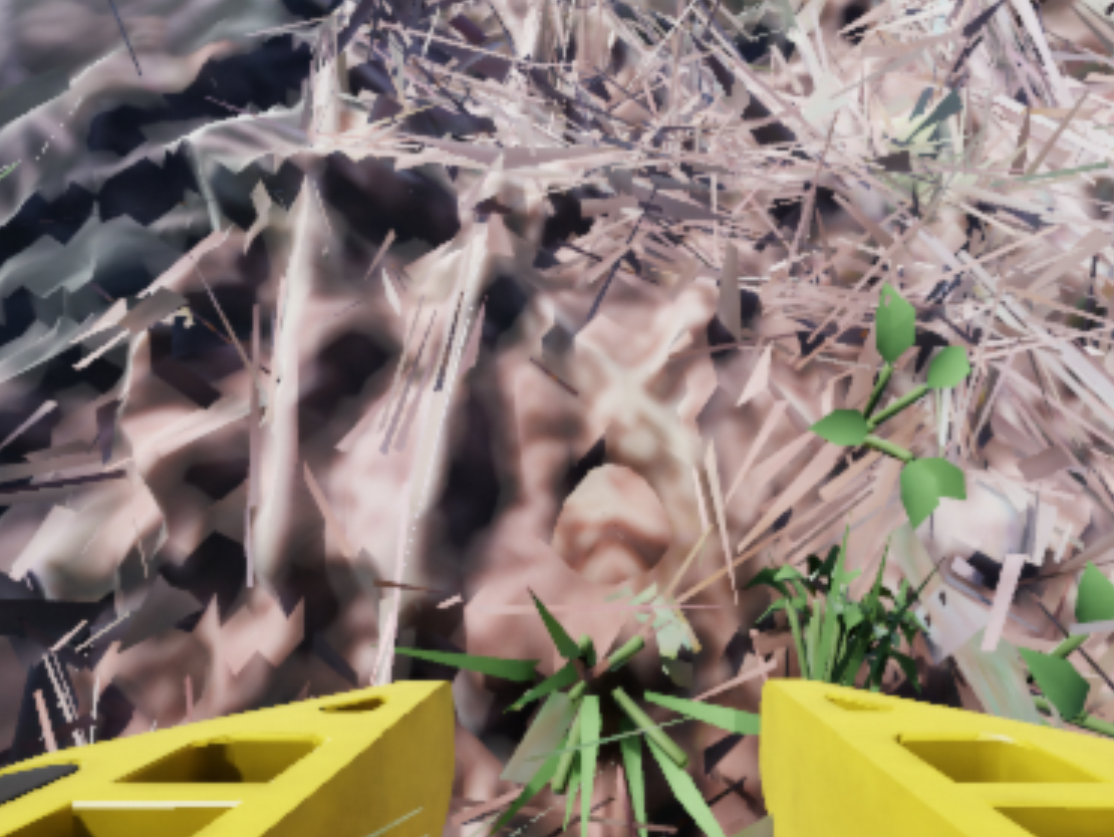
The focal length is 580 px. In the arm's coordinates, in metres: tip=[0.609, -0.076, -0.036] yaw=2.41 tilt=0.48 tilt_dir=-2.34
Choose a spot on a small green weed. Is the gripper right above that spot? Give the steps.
Small green weed: at (835, 426)
Spot straight below the gripper: (603, 703)
Gap right in the image ≈ 0.037 m
Gap up in the image ≈ 0.040 m
Image right, in the arm's axes = (cos(yaw), sin(yaw)) = (cos(2.41), sin(2.41)) = (-0.744, 0.668)
Image up, in the arm's axes = (-sin(yaw), cos(yaw)) = (-0.668, -0.744)
Move = gap right × image right + gap up × image up = 0.037 × (-0.744, 0.668) + 0.040 × (-0.668, -0.744) = (-0.054, -0.005) m
Goal = tip + move = (0.609, -0.076) + (-0.054, -0.005) = (0.555, -0.081) m
Length of the move = √((-0.054)² + (-0.005)²) = 0.054 m
Lined up (within 0.02 m)? 0.054 ≥ 0.02, so no
